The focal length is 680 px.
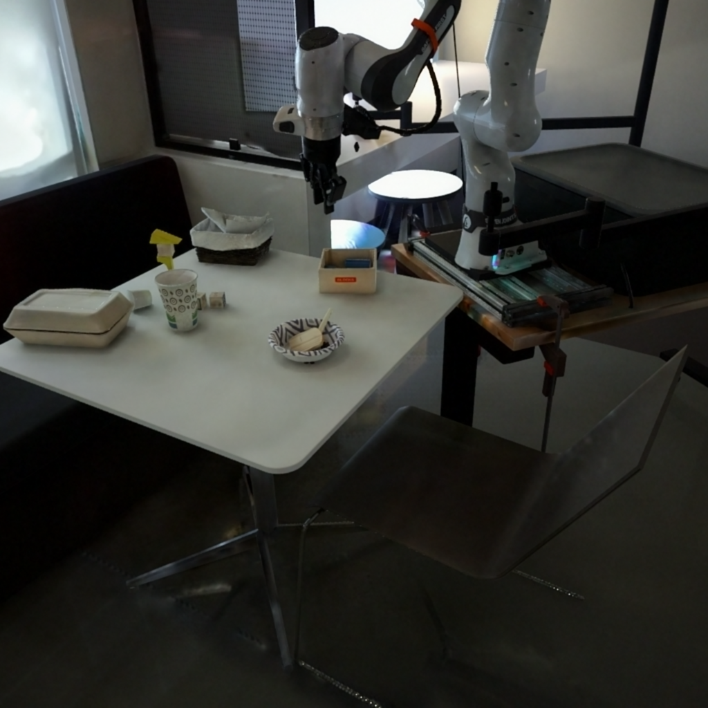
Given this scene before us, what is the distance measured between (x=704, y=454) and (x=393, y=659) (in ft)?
4.128

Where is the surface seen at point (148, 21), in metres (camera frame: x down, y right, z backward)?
(-1.157, -0.715, -2.374)

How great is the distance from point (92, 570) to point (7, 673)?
0.316 metres

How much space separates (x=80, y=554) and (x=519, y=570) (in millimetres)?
1201

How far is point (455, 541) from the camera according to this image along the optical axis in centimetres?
130.2

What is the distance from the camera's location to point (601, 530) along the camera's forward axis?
192.6 cm

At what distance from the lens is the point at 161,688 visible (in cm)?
154.6

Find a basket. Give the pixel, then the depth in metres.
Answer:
[209, 237], 1.732 metres

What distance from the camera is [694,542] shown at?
6.170ft

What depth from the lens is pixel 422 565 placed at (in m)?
1.834

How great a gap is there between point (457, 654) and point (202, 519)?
0.823m

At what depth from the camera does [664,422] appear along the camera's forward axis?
235.0cm

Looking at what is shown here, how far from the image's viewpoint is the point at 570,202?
164.9cm

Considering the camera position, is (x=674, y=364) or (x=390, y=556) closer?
(x=674, y=364)

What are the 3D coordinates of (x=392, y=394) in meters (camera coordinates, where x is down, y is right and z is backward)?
(0.150, 0.142, -2.532)

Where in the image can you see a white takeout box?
(31, 323)

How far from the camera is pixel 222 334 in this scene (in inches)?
56.82

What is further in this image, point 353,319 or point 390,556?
point 390,556

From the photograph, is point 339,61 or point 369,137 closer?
point 339,61

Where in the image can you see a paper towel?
[245,228]

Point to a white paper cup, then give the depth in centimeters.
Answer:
(181, 318), 143.8 centimeters

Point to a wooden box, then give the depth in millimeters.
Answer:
(351, 276), 1585 millimeters
